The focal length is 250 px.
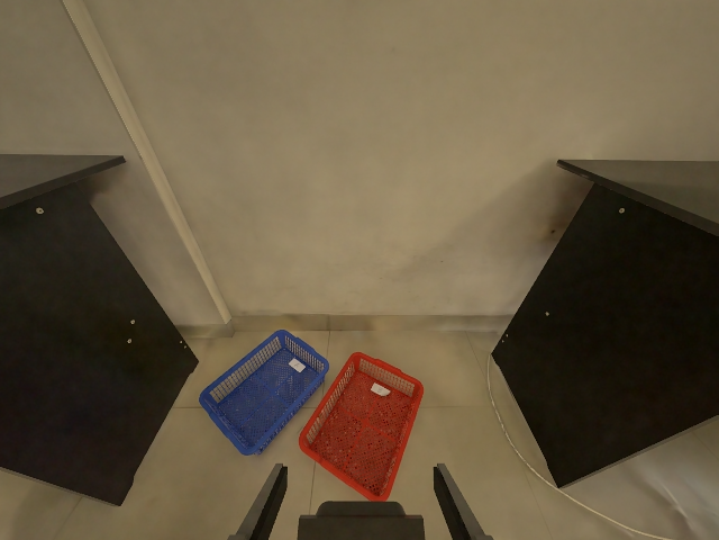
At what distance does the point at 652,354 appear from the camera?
1.521 feet

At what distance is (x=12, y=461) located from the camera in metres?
0.432

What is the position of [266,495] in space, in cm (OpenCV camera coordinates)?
(-4.5, 10.8, 11.8)

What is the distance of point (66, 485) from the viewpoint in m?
0.514

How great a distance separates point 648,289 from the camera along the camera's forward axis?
46.9cm

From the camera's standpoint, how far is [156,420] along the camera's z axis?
0.749 m

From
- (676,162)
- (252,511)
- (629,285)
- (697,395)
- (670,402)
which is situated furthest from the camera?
(676,162)

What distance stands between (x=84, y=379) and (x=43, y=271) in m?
0.252

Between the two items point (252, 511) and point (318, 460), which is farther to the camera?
point (318, 460)

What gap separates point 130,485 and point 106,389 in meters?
0.297

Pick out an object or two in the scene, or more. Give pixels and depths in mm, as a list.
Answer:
- blue basket (205, 399): 763 mm
- red basket (353, 359): 884 mm

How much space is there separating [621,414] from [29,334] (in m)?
1.178

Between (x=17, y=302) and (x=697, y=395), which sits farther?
(x=17, y=302)

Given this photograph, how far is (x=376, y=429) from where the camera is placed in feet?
2.553

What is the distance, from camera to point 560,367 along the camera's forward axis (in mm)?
670

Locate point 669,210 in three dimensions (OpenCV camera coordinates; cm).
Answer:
(52.2, -10.0, 41.4)

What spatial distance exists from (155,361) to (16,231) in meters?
0.464

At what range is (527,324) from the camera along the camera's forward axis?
2.608 feet
